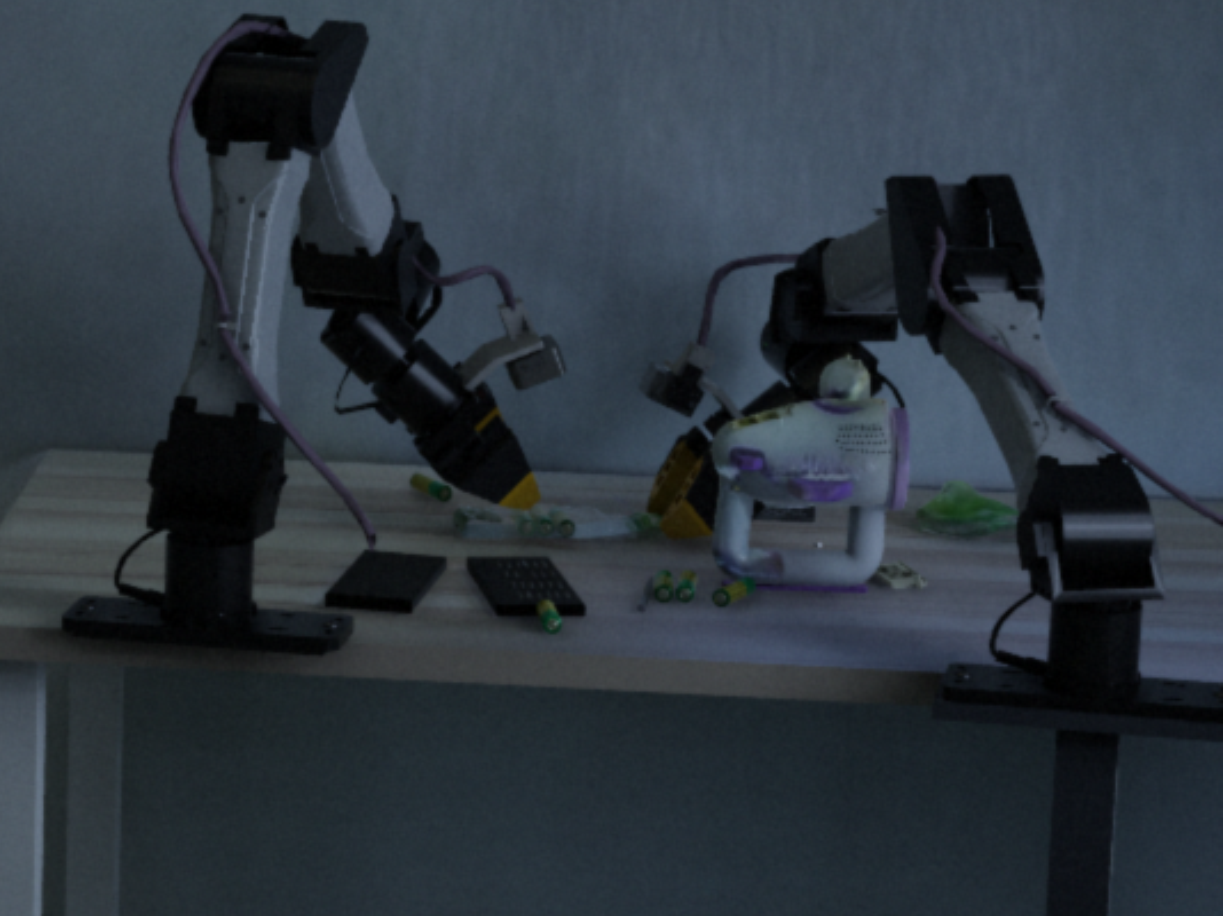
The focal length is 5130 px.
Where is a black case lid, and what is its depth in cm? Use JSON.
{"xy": [397, 575], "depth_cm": 376.9}
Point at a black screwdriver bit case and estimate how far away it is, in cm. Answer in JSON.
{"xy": [532, 578], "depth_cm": 378.1}
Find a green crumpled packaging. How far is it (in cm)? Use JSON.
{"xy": [956, 502], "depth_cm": 401.0}
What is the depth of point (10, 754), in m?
3.681
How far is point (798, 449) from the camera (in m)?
3.749
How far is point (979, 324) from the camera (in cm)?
363.6
